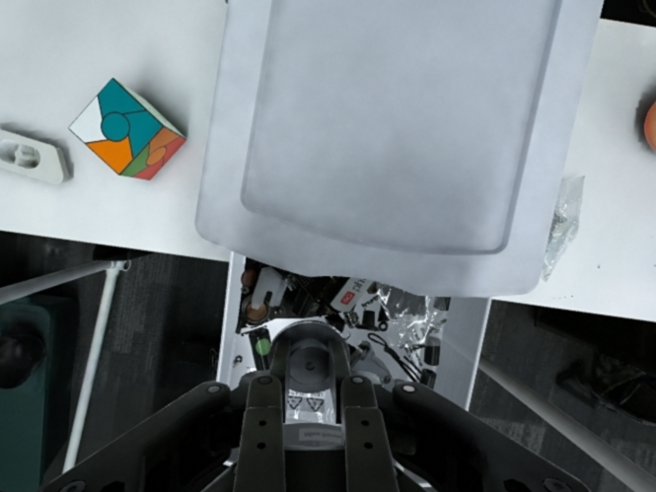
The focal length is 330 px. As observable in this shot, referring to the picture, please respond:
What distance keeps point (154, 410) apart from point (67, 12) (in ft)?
4.081

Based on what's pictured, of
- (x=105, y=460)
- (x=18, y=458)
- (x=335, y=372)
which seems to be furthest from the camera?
(x=18, y=458)

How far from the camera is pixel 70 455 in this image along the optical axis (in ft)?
3.616

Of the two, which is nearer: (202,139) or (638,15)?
(202,139)

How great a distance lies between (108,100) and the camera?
0.252m

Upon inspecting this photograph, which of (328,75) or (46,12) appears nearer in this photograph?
(328,75)

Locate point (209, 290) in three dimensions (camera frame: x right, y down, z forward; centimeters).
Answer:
(-42.5, 15.1, 111.8)

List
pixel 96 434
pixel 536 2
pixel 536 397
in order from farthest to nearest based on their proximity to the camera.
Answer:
1. pixel 96 434
2. pixel 536 397
3. pixel 536 2

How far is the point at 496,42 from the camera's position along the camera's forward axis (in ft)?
0.541

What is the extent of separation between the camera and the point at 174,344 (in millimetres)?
1128

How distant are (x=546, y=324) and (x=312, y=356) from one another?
1296 millimetres

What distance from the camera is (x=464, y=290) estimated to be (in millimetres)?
176

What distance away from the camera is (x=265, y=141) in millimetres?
159

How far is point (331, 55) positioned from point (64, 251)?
4.217 feet

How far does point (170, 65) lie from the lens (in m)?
0.305

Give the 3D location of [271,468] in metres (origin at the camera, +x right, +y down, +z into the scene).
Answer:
(-0.015, 0.054, 0.081)

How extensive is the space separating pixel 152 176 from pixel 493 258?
0.307 meters

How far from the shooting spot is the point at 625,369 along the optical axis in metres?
1.265

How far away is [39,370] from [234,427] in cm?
119.8

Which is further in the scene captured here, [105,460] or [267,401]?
[267,401]

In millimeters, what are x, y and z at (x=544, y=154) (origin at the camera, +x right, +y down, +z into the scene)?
(106, -47, 171)

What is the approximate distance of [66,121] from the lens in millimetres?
302

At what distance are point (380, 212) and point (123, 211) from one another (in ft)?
0.922
